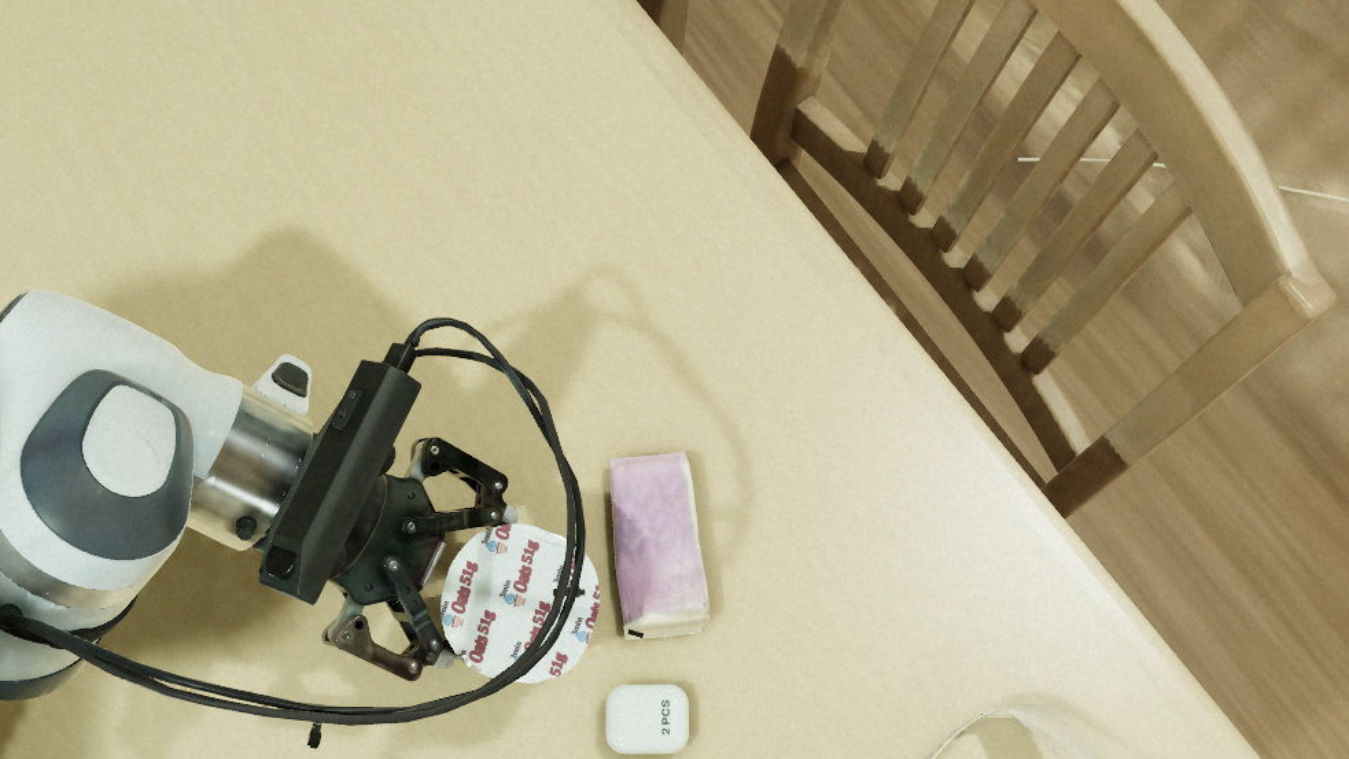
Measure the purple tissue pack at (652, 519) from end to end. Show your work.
Real span: about 12.1 cm
Opposite edges: (644, 455), (669, 636)
Apparent span = sqrt((669 - 644)^2 + (636 - 455)^2) = 183 px
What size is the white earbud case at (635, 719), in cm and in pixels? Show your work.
Real span: about 5.4 cm
Opposite edges: (605, 719), (688, 719)
Apparent span = 688 - 605 = 83 px
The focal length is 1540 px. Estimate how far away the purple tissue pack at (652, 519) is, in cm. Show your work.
Distance = focal length * real span / apparent span = 1540 * 12.1 / 183 = 101.8 cm
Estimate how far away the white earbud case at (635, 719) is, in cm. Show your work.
Distance = focal length * real span / apparent span = 1540 * 5.4 / 83 = 100.2 cm
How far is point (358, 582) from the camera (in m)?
0.92
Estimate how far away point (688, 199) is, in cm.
109.3
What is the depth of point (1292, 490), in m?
1.84
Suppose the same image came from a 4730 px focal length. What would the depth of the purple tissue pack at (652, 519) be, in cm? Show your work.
Distance = focal length * real span / apparent span = 4730 * 12.1 / 183 = 312.7 cm
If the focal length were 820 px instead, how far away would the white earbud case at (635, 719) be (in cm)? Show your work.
Distance = focal length * real span / apparent span = 820 * 5.4 / 83 = 53.3 cm
